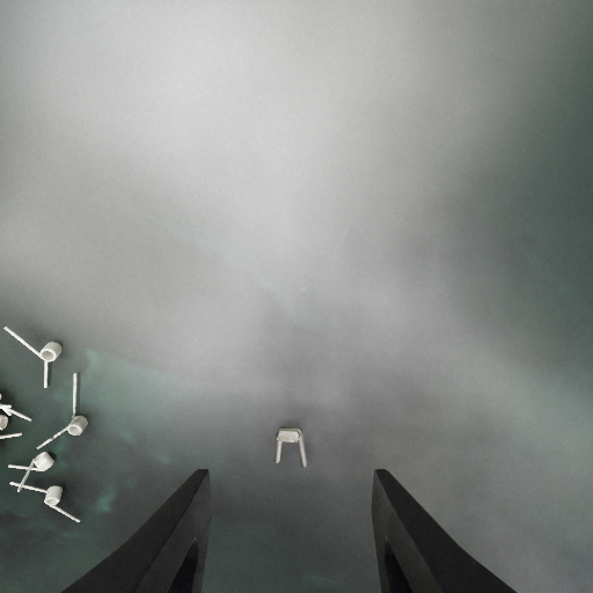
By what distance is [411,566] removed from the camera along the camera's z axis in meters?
0.070

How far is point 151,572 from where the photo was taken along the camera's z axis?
0.206ft

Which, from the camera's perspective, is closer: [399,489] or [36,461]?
[399,489]

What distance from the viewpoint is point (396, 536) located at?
0.079m

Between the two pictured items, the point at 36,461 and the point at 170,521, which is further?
the point at 36,461

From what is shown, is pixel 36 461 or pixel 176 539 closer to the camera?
pixel 176 539

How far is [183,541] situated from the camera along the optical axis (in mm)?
78

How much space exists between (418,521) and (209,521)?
0.052 m

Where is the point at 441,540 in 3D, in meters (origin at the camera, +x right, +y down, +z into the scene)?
(0.025, 0.041, 0.069)

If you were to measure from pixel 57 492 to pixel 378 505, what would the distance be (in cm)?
11.2

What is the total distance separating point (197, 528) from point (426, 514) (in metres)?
0.048

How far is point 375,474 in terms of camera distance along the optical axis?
0.320ft

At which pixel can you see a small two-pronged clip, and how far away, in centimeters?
(282, 433), 13.2 centimeters

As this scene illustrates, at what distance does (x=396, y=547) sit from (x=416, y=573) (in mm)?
11

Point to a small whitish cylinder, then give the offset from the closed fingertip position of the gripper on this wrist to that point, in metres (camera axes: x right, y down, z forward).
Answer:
(81, 424), offset (-0.068, -0.007, 0.029)

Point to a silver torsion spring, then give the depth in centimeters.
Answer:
(52,493), 13.9 centimeters

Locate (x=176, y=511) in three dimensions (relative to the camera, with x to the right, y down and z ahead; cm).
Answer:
(-2.3, 4.1, 7.8)

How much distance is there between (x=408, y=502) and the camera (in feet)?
0.269

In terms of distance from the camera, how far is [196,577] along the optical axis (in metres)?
0.087

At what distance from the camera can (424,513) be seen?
78mm
